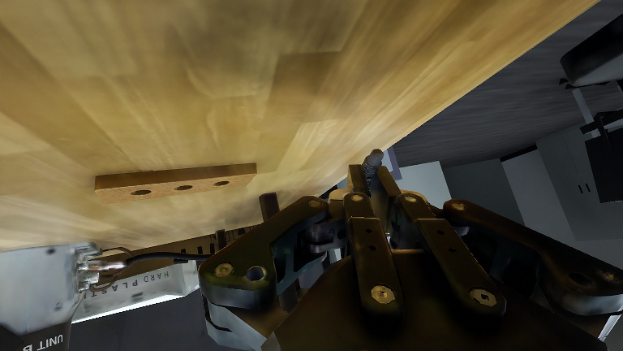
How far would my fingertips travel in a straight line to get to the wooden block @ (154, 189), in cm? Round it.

about 16 cm

